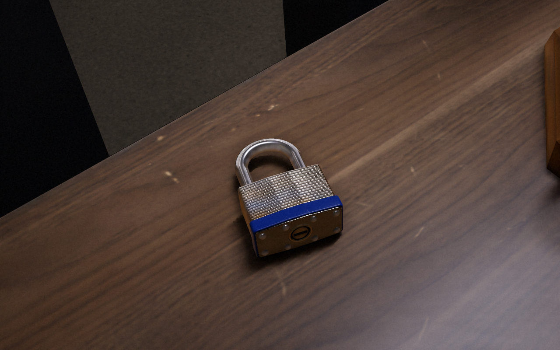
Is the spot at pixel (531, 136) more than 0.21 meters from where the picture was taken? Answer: yes
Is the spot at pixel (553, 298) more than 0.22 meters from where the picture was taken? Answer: yes
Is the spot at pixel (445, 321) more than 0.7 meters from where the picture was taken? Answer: no
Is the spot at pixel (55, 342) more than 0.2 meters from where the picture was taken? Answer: yes
